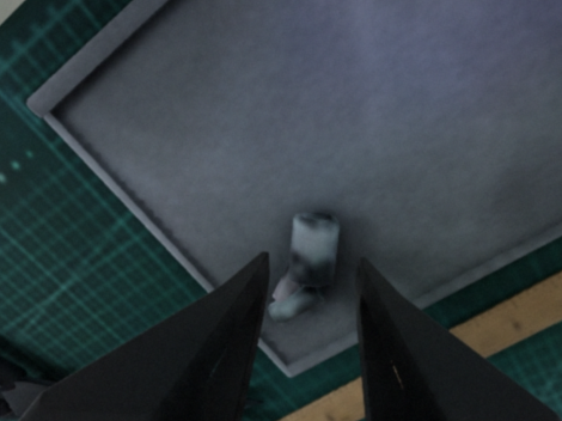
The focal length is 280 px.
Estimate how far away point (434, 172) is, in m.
0.120
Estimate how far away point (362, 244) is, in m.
0.130
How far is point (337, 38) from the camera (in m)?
0.104
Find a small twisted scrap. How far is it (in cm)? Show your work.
Pixel: (311, 266)
Endpoints: (294, 318), (323, 212)
Size in pixels = sqrt((323 - 294)^2 + (318 - 212)^2) = 110 px
True size: about 4.9 cm
Depth = focal length * true size / size in pixels = 280 * 4.9 / 110 = 12.5 cm
